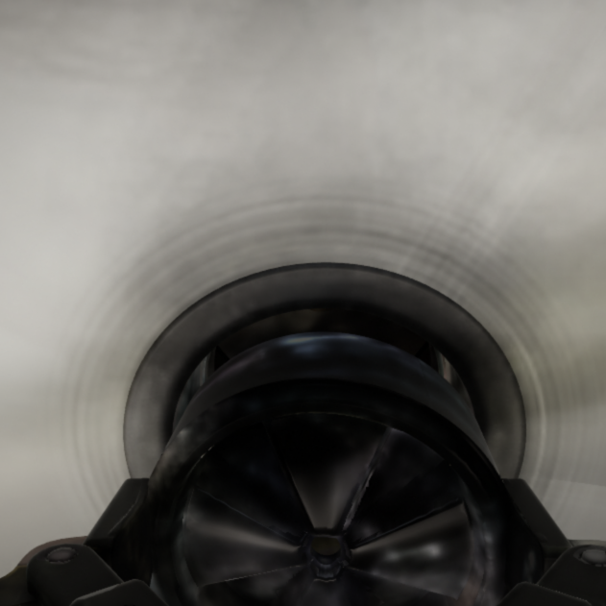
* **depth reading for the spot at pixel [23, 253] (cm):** 17.5
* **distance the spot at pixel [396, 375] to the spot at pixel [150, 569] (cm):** 7.2
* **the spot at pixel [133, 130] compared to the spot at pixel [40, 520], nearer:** spot at pixel [133, 130]
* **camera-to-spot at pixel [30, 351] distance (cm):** 18.6
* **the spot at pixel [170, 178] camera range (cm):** 16.7
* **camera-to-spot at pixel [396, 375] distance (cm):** 15.9
